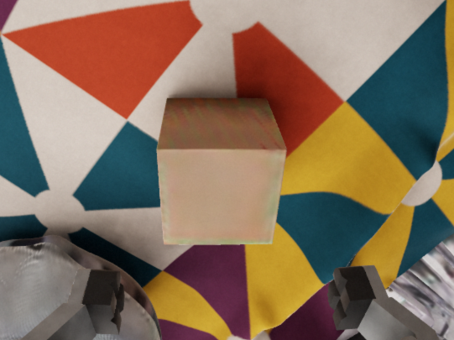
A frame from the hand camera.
(1) The light wooden cube — how wide is it in reality?
A. 5.9 centimetres
B. 2.7 centimetres
C. 12.6 centimetres
D. 26.9 centimetres
Solution: A
